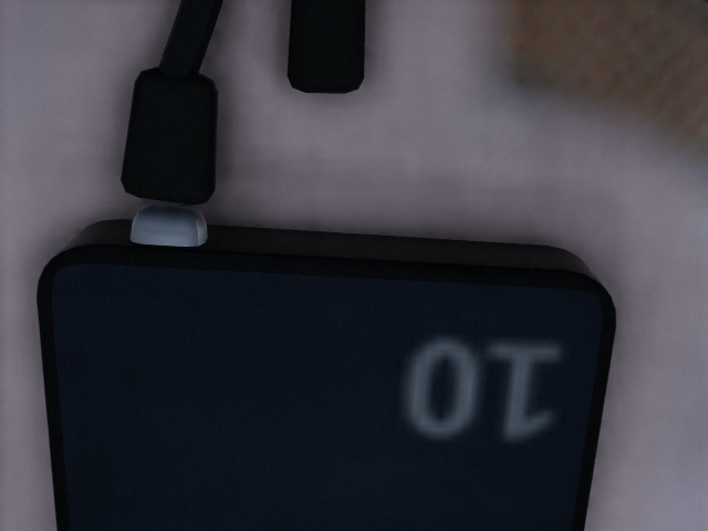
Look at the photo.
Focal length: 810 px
Q1. If you stretched a string from the point at column 246, row 357 straight to the point at column 434, row 365, how long would it be? [inches] No need to be exact.
A1. ~1 inch

Q2. Give the depth of the power bank cable at column 322, row 63 relative to the camera. [inches] No need to be exact.
A2. ~4 inches

Q3. camera to the point at column 672, row 115 distance pls
[inches] No need to be exact.
A3. ~4 inches

Q4. Now find how far the power bank cable at column 322, row 63 is from the point at column 29, row 263. [inches] No need to be exact.
A4. ~2 inches

Q5. please estimate depth for the point at column 434, row 365
[inches] No need to be exact.
A5. ~4 inches

Q6. how far away is the point at column 245, row 205 from the camera in this shot
[inches] No need to be exact.
A6. ~4 inches

